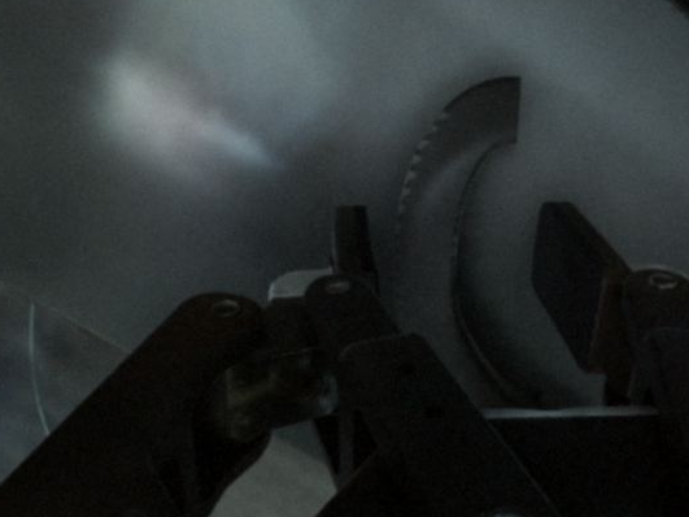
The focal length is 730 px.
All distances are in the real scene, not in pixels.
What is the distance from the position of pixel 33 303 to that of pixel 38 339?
50 mm

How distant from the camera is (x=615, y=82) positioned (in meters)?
0.175

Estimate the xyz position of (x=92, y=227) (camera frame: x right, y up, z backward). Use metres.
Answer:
(-0.061, 0.007, -0.175)

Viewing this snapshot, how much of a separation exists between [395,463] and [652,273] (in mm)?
67

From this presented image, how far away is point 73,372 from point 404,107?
0.900 meters

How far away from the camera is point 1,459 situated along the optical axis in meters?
0.994

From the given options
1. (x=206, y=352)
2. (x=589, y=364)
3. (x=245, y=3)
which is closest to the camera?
(x=206, y=352)

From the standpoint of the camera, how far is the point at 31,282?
0.583 ft

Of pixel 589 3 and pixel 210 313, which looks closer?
pixel 210 313

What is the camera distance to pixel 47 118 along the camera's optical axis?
0.169 m

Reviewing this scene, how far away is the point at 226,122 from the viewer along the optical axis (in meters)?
0.172

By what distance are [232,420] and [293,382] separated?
0.037 ft

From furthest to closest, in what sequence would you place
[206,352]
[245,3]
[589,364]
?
[245,3], [589,364], [206,352]

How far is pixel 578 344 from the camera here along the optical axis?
14.3 cm

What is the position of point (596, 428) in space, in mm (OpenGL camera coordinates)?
(32, -22, -94)

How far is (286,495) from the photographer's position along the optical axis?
1.034 meters

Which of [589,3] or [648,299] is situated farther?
[589,3]

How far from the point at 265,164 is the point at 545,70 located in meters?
0.071

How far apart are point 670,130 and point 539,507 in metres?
0.135

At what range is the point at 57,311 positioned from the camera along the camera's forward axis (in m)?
0.180

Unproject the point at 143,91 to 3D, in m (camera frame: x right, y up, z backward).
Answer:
(-0.047, 0.039, -0.169)

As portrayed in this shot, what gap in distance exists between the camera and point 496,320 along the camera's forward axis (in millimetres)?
188
